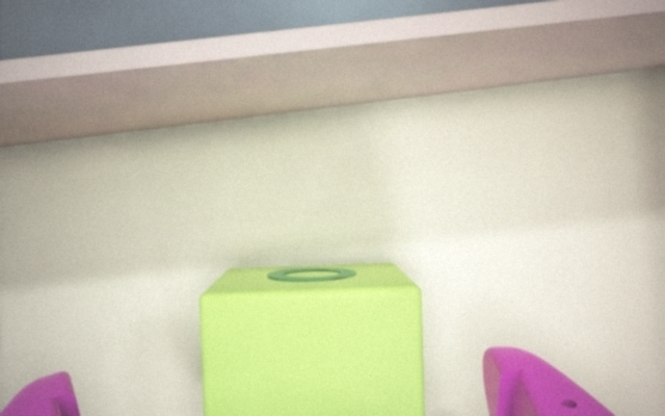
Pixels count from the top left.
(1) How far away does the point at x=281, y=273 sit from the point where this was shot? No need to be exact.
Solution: roughly 11 centimetres
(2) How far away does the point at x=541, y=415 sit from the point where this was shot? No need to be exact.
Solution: roughly 7 centimetres
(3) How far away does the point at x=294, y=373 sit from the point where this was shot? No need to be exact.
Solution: roughly 9 centimetres
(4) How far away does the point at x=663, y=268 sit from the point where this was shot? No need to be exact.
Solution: roughly 13 centimetres
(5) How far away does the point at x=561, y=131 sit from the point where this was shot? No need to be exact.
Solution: roughly 12 centimetres
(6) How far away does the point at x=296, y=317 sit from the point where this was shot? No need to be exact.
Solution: roughly 9 centimetres
